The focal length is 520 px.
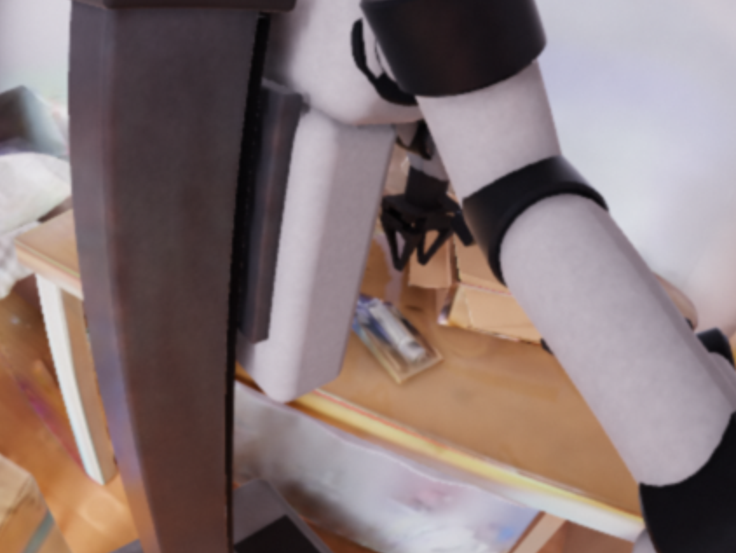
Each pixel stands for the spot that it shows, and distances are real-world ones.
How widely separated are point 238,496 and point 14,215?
3.718 feet

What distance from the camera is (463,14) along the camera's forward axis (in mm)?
230

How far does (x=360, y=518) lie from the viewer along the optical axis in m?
1.175

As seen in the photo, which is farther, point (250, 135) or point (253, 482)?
point (253, 482)

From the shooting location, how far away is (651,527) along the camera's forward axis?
18.2cm

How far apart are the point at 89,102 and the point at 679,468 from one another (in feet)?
1.221

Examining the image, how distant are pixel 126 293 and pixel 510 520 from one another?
101.6cm

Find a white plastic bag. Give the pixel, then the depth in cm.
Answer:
(18,192), 145.0 cm

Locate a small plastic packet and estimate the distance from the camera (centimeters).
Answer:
[405,351], 74.2 centimeters

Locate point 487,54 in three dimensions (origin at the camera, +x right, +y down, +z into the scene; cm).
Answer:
(6.1, -11.5, 24.5)

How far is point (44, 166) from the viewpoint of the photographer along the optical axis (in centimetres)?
154.3

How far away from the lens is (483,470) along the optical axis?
0.630 meters

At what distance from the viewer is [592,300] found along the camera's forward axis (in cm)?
23.9

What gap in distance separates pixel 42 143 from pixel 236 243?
1.906 metres

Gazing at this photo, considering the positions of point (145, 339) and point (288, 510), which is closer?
point (145, 339)

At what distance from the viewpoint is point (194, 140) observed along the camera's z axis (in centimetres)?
31.0

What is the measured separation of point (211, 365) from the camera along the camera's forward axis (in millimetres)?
430

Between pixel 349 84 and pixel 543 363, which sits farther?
pixel 543 363

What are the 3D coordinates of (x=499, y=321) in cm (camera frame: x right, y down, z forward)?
(20.6, 7.0, 78.9)
